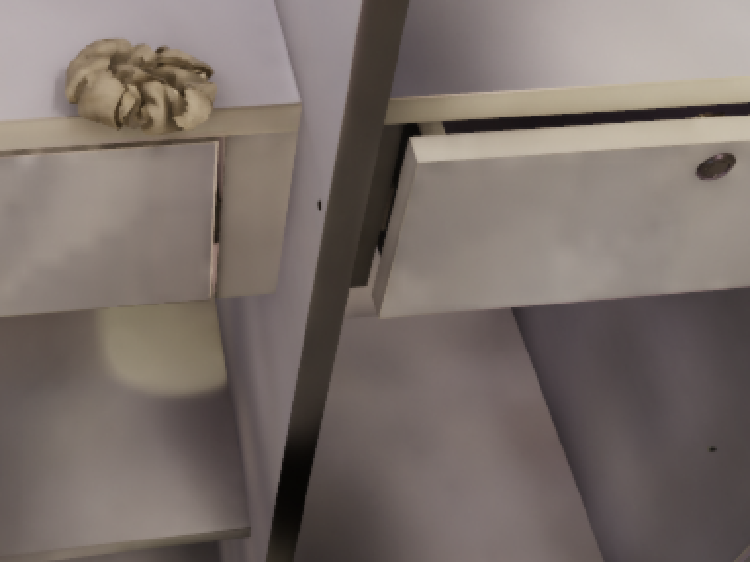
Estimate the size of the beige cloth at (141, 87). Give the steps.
Actual span ≈ 8.6 cm
Endpoints: (67, 76), (215, 99)
Span in pixels = sqrt((215 - 67)^2 + (99 - 76)^2) = 150 px
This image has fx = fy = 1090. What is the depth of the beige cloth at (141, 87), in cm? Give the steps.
Distance from the camera = focal length * actual span / span in pixels = 1090 * 8.6 / 150 = 62.5 cm
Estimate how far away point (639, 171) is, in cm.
70.4
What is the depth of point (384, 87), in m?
0.543
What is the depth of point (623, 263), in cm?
78.1
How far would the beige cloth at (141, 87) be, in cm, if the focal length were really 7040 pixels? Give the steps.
Distance from the camera = focal length * actual span / span in pixels = 7040 * 8.6 / 150 = 403.6 cm
